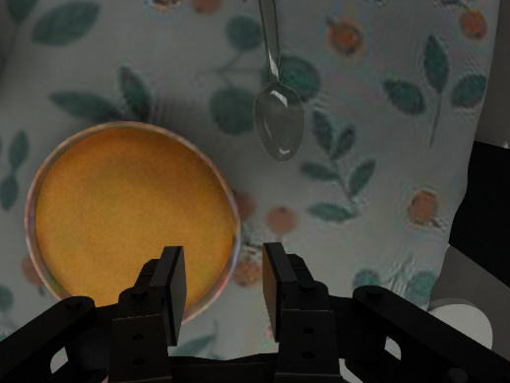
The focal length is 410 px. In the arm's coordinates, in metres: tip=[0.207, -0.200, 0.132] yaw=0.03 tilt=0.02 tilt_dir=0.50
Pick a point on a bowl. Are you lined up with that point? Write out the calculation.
Bowl: pixel (61, 295)
Going straight down, the gripper lands at: (220, 223)
Gap right in the picture ≈ -0.092 m
Gap up in the picture ≈ -0.036 m
Picture right, in the arm's axes = (cos(yaw), sin(yaw)) = (cos(0.03), sin(0.03)) = (1.000, 0.030)
Picture up, in the arm's axes = (-sin(yaw), cos(yaw)) = (-0.030, 1.000)
Move = gap right × picture right + gap up × picture up = -0.092 × (1.000, 0.030) + (-0.036) × (-0.030, 1.000) = (-0.091, -0.039) m
Goal = tip + move = (0.207, -0.200) + (-0.091, -0.039) = (0.116, -0.239) m
Length of the move = √((-0.091)² + (-0.039)²) = 0.099 m
Lined up (within 0.02 m)? 0.099 ≥ 0.02, so no
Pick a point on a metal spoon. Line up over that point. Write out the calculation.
Metal spoon: pixel (277, 123)
Going straight down, the gripper lands at: (220, 223)
Gap right in the picture ≈ 0.037 m
Gap up in the picture ≈ 0.049 m
Picture right, in the arm's axes = (cos(yaw), sin(yaw)) = (cos(0.03), sin(0.03)) = (1.000, 0.030)
Picture up, in the arm's axes = (-sin(yaw), cos(yaw)) = (-0.030, 1.000)
Move = gap right × picture right + gap up × picture up = 0.037 × (1.000, 0.030) + 0.049 × (-0.030, 1.000) = (0.036, 0.050) m
Goal = tip + move = (0.207, -0.200) + (0.036, 0.050) = (0.243, -0.150) m
Length of the move = √(0.036² + 0.050²) = 0.062 m
Lined up already (within 0.02 m)? 0.062 ≥ 0.02, so no
